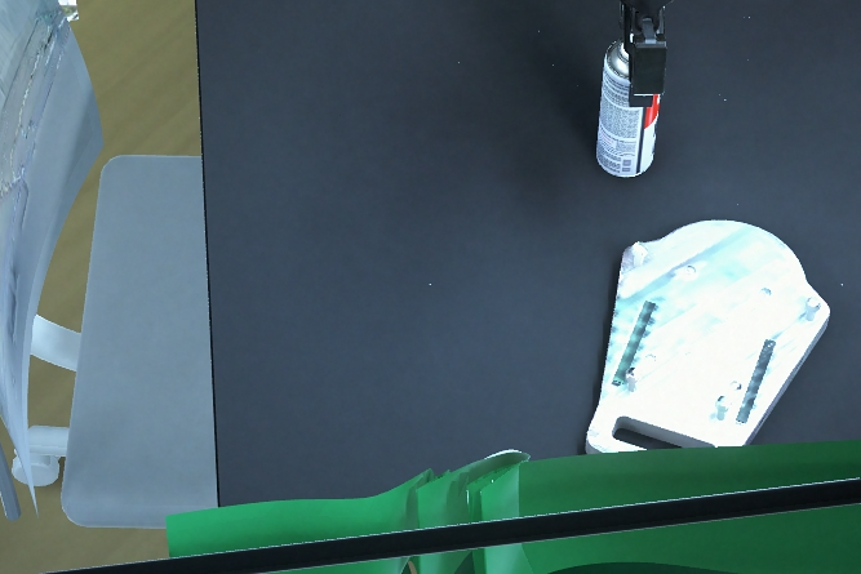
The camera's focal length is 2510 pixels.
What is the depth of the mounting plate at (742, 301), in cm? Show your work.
Real size ≈ 16.7 cm
Opposite edges: (612, 327), (801, 365)
Apparent size = √((801 − 612)² + (365 − 327)²) = 193 px
Depth = focal length × real size ÷ apparent size = 2510 × 16.7 ÷ 193 = 217.2 cm
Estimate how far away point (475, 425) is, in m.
2.175
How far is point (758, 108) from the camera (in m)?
2.379
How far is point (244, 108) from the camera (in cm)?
239.1
